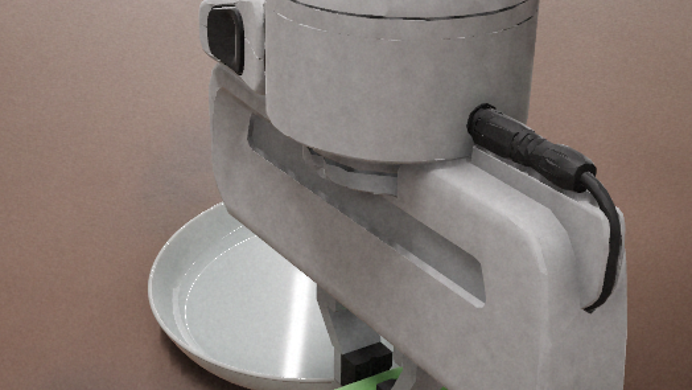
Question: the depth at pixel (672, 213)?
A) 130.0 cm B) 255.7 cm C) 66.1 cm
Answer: C

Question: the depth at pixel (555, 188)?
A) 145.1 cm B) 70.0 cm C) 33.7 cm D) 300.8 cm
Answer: C

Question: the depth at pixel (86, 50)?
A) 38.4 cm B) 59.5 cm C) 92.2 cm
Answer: C

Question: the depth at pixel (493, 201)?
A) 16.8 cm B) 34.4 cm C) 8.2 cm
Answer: B

